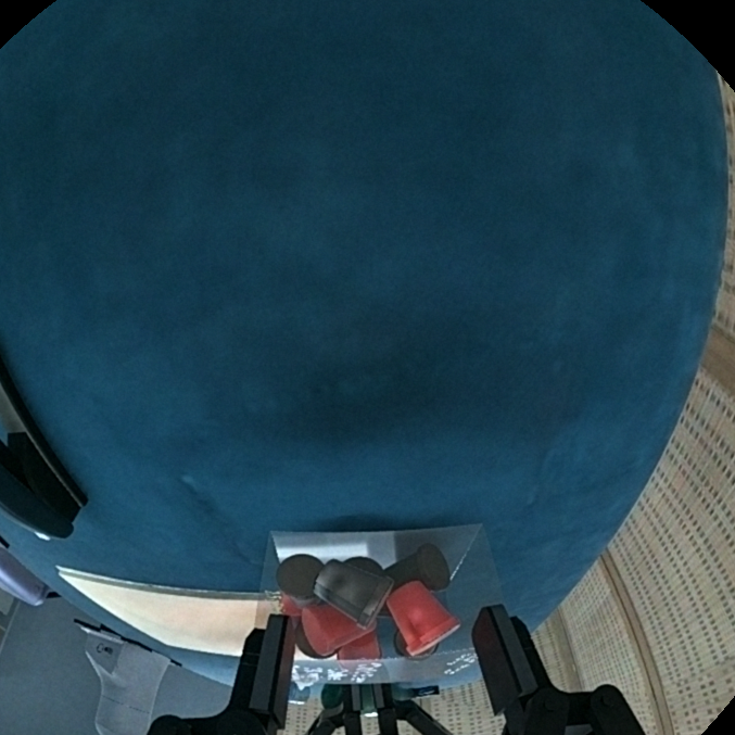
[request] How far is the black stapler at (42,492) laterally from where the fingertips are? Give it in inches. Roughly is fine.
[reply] left 7 in
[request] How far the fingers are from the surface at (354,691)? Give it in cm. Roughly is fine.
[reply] 14 cm
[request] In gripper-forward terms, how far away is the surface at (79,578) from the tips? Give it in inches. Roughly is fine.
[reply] 4 in
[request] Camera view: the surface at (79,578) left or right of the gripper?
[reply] left
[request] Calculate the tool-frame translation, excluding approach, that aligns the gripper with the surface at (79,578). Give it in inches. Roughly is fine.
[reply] left 12 in, down 6 in
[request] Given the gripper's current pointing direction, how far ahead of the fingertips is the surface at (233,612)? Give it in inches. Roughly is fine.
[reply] 4 in
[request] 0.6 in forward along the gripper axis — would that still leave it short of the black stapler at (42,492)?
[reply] yes
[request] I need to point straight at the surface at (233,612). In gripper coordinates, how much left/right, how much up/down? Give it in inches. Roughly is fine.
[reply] left 4 in, down 5 in
